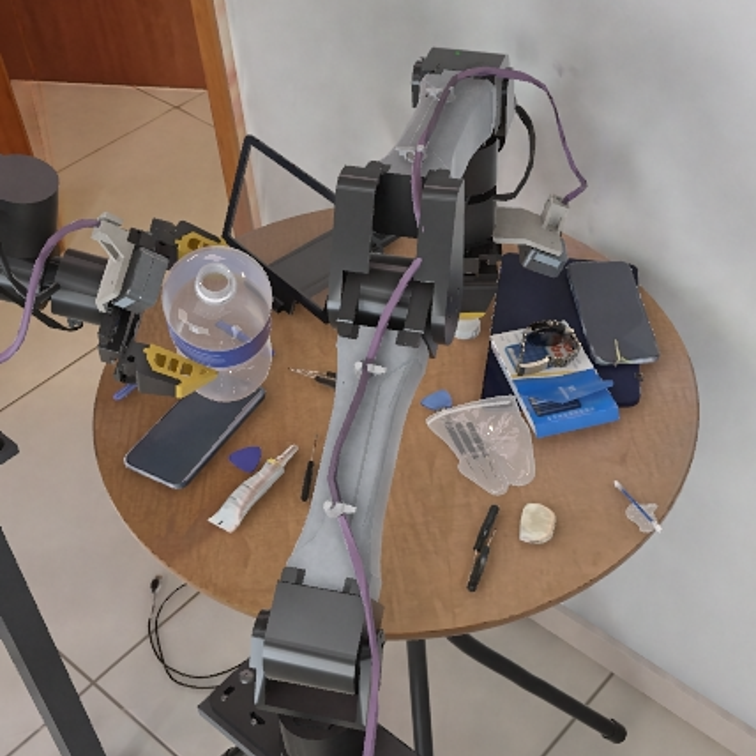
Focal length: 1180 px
**Question:** Exceeds 10 cm in width: the clear zip bag located at (484,438)? Return a boolean.
**Answer:** false

**Question:** What is the depth value of the clear water bottle located at (216,313)?
**Answer:** approximately 91.7 cm

**Question:** The wristwatch — how wide is it in reality?
**Answer:** approximately 6.0 cm

**Question:** How far off is the clear zip bag located at (484,438) from whoever took this picture?
**Answer:** approximately 110.9 cm

